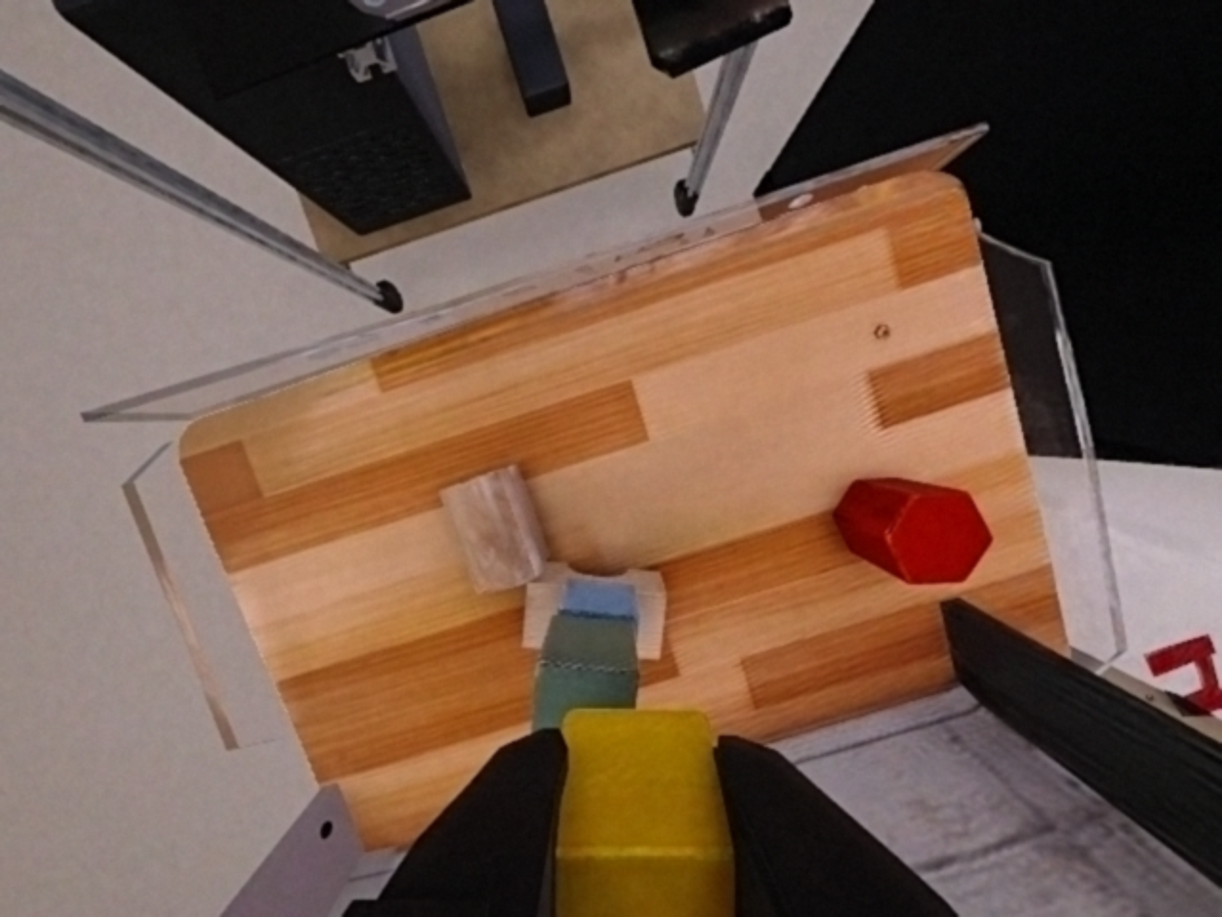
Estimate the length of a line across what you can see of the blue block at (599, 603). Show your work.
True size ≈ 3.1 cm
Edges: (563, 593), (639, 615)
Size in the image = √((639 - 563)² + (615 - 593)²) = 79 px
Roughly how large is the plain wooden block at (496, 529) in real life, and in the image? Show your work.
True size ≈ 4.9 cm
Edges: (477, 477), (517, 586)
Size in the image = √((517 - 477)² + (586 - 477)²) = 116 px
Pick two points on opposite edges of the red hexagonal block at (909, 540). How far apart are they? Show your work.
True size ≈ 4.3 cm
Edges: (902, 580), (921, 481)
Size in the image = √((921 - 902)² + (580 - 481)²) = 101 px
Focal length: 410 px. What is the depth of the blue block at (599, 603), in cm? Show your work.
Depth = focal length × true size / size in the image = 410 × 3.1 / 79 = 16.1 cm
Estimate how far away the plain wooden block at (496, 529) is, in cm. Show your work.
Depth = focal length × true size / size in the image = 410 × 4.9 / 116 = 17.3 cm
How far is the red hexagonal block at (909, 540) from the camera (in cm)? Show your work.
Depth = focal length × true size / size in the image = 410 × 4.3 / 101 = 17.5 cm
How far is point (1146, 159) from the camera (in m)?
0.26
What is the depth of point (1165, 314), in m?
0.28
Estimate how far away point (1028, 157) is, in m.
0.32
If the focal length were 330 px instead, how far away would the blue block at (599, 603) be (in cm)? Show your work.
Depth = focal length × true size / size in the image = 330 × 3.1 / 79 = 12.9 cm
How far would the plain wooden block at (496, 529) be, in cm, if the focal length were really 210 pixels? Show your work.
Depth = focal length × true size / size in the image = 210 × 4.9 / 116 = 8.9 cm
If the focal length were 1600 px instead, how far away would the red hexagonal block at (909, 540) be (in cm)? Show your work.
Depth = focal length × true size / size in the image = 1600 × 4.3 / 101 = 68.1 cm
